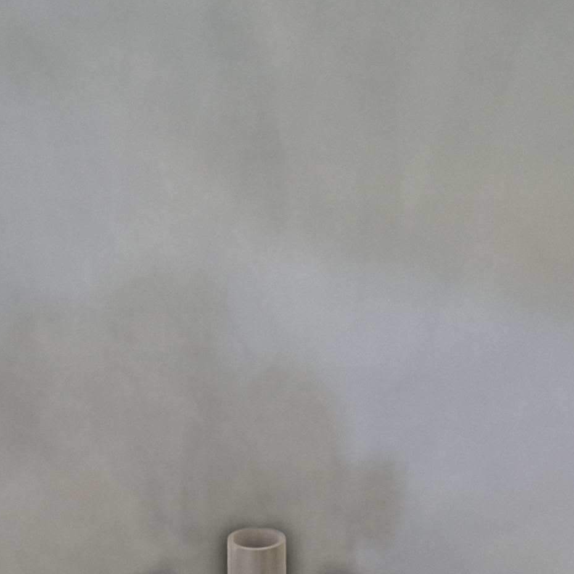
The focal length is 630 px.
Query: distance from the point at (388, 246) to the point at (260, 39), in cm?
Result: 8.1
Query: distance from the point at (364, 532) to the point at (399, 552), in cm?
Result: 1.4
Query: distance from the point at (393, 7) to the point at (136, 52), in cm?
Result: 8.7
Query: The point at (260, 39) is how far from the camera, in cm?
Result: 21.4
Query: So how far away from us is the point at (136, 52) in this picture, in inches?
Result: 8.5
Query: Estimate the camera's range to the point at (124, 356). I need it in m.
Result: 0.214
